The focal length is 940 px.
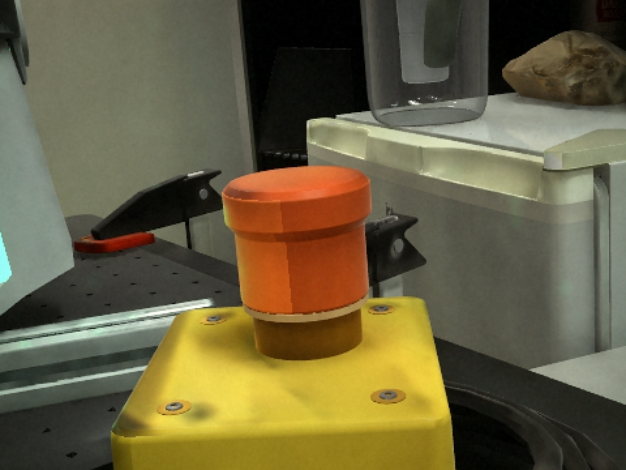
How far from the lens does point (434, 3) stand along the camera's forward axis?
857 millimetres

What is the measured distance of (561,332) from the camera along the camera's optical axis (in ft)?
2.252

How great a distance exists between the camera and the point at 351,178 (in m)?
0.243

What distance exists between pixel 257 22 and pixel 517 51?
90.5 cm

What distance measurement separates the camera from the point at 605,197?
2.197ft

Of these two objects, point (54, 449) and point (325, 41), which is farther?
point (325, 41)

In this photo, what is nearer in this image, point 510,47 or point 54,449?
point 54,449

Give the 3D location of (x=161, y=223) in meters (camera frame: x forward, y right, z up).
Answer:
(0.613, -0.100, 0.007)

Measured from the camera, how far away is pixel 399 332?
0.860 ft

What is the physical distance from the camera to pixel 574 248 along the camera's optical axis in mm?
674

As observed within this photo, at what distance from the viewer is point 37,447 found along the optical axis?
0.324m

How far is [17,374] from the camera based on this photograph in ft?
1.178

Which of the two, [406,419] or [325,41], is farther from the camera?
[325,41]

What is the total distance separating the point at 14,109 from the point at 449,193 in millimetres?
453

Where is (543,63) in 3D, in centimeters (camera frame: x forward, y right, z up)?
(103.2, 25.2, 18.8)

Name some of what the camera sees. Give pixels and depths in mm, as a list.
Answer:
- brown paper bag (561, 78): 987 mm

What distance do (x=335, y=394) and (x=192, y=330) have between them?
0.068m

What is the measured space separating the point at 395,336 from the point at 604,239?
1.498ft
